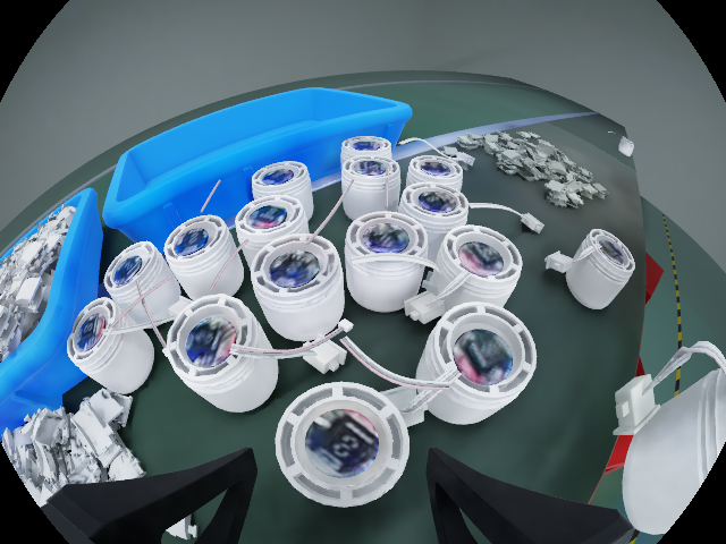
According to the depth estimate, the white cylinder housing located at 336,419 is 9.7 cm from the camera.
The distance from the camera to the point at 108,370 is 11.1 cm.
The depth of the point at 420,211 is 18.5 cm.
